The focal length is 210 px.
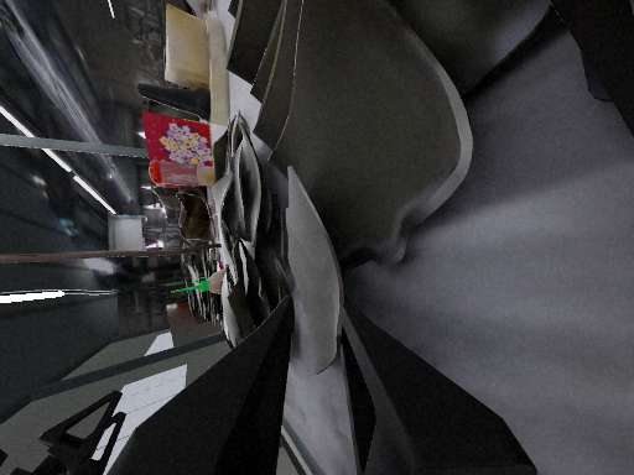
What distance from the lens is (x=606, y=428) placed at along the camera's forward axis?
0.062m

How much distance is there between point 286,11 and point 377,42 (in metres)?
0.068

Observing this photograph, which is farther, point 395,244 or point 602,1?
point 395,244

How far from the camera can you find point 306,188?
0.582 feet

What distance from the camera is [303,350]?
0.788 feet

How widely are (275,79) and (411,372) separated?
0.188 m

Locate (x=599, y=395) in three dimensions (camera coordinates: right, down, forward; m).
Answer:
(0.086, 0.048, 0.063)

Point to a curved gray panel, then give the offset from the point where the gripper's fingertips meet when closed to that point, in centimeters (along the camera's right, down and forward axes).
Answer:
(321, 281), offset (0.4, -0.7, 2.3)

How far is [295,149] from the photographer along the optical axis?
0.170m

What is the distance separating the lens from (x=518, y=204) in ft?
0.244

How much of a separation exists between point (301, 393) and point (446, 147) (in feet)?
0.981

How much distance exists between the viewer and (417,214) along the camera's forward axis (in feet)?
0.299

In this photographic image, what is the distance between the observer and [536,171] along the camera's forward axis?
0.070 m

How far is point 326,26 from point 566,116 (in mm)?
106

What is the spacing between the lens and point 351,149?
123 millimetres

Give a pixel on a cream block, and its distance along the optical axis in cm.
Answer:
(197, 45), 43.2 cm

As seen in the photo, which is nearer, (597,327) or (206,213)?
(597,327)

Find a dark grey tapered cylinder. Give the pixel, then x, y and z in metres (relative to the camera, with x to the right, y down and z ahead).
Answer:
[196,100], at (-0.267, -0.302, 0.457)

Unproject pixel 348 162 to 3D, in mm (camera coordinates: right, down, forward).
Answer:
(20, -47, 129)

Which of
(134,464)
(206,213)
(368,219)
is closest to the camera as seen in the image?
(134,464)
